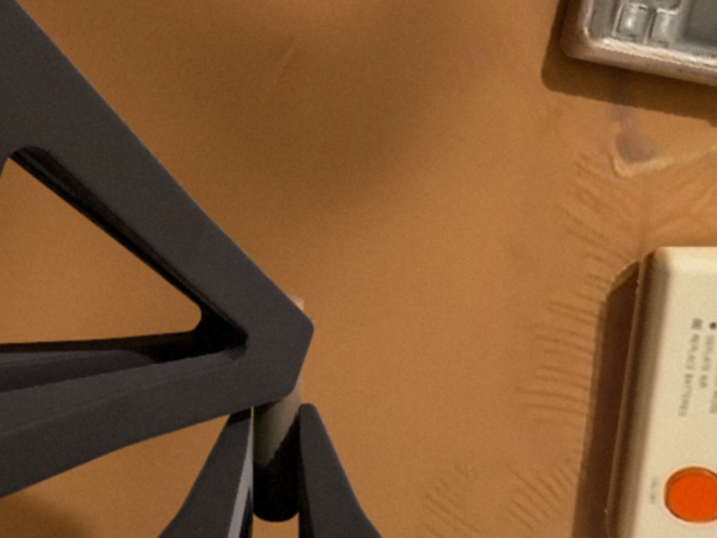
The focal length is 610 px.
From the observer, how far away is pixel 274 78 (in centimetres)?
21.5

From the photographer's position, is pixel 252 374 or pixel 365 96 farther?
pixel 365 96

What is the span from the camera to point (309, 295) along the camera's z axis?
23.3 centimetres

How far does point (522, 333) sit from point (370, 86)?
0.376 feet

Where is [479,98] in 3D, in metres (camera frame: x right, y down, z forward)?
(0.043, -0.062, 0.233)

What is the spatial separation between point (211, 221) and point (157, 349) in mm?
30

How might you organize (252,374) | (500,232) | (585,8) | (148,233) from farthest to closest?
(500,232), (585,8), (252,374), (148,233)

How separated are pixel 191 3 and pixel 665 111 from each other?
0.590 feet

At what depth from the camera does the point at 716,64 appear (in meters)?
0.235

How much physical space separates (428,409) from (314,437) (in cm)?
15.5

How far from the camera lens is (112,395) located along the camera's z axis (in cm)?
8.3

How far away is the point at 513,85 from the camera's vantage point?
0.770 ft

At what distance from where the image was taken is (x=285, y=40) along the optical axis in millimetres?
214

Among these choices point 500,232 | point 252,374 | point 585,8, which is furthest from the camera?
point 500,232

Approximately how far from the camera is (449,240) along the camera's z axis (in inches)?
9.49

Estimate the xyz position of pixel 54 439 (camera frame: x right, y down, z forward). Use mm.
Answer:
(-40, 23, 76)

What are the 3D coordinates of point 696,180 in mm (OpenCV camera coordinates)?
(130, -34, 258)

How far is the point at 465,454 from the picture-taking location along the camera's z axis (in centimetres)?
26.1

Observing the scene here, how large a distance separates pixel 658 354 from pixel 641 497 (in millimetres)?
59

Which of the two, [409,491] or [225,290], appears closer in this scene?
[225,290]

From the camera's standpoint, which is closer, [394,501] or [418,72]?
[418,72]

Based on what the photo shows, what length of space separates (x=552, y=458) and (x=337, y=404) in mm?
98

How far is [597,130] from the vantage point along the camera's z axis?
245mm
